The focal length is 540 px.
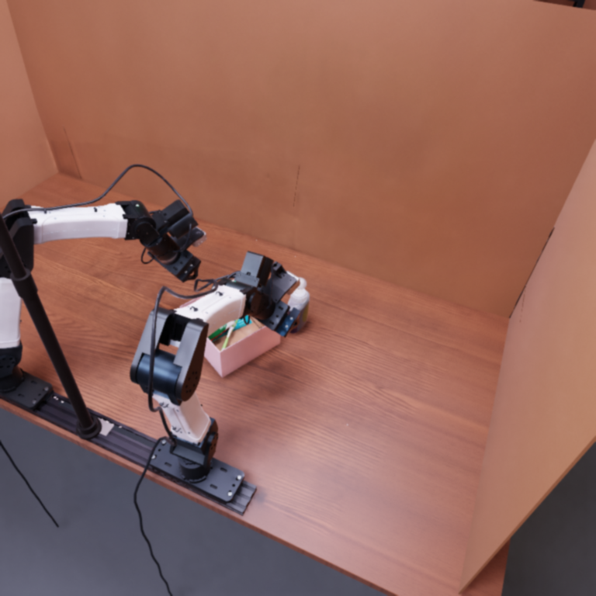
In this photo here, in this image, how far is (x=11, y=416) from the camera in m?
2.065

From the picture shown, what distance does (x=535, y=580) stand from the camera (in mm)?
1734

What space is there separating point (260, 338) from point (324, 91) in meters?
0.625

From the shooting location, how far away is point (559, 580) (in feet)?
5.699

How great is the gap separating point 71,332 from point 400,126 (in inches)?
38.86

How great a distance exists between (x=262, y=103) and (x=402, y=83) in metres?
0.377

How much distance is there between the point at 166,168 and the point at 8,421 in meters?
1.174

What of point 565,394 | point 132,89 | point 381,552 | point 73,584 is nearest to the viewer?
point 565,394

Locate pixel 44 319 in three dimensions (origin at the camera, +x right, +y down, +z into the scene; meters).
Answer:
(-0.441, 0.037, 0.938)

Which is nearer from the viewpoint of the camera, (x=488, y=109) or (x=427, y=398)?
(x=488, y=109)

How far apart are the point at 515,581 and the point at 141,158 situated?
1.804 meters

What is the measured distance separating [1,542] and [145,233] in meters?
1.283

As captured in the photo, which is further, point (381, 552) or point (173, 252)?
point (173, 252)

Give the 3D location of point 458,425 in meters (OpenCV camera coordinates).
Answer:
(0.378, 0.301, 1.270)

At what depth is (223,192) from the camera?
1.653 meters

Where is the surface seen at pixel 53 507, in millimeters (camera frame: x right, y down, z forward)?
(-833, 714, 1832)

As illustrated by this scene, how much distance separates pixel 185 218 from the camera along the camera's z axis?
3.897ft

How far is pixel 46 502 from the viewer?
184.4cm

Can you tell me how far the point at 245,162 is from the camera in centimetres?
154.5

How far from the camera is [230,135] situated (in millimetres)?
1509

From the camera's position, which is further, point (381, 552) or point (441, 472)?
point (441, 472)

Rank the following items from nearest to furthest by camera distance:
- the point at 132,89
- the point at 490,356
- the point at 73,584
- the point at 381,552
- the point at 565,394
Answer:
the point at 565,394, the point at 381,552, the point at 490,356, the point at 132,89, the point at 73,584

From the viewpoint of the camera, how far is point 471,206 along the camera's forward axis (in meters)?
1.338
